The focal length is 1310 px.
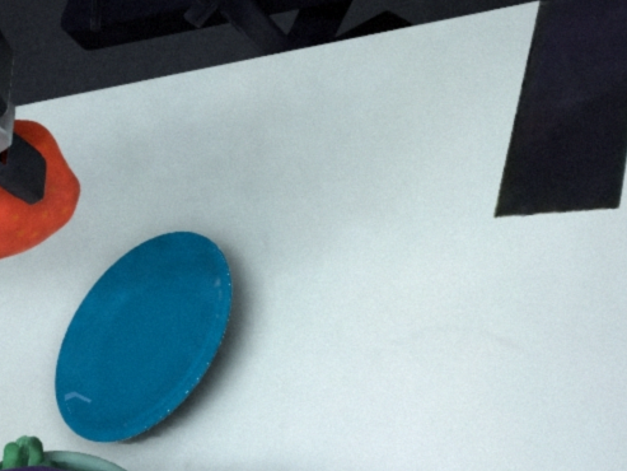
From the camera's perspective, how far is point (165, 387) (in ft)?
1.757

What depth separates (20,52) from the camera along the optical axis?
2277mm

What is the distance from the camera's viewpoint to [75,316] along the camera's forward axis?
1.935 feet

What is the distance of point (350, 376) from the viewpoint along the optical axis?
1.634ft

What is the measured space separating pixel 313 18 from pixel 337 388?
316mm

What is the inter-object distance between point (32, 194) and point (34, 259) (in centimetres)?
17.5

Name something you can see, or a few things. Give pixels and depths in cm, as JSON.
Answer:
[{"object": "blue plate", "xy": [136, 329], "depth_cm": 56.9}]

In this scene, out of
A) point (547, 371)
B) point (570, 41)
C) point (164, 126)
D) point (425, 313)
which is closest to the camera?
point (547, 371)

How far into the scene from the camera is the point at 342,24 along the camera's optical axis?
1847 millimetres

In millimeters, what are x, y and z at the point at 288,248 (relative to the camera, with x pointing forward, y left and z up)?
(551, 11, -6)

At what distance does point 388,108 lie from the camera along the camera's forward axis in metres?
0.563

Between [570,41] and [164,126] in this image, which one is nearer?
[570,41]

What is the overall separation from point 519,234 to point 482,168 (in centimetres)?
3.9

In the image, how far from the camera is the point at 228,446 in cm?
51.3

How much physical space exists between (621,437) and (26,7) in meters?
2.075

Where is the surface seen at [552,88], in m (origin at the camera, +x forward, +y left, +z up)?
(0.518, -0.094, 0.058)

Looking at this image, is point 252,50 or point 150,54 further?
point 150,54

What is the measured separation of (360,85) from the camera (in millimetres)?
580
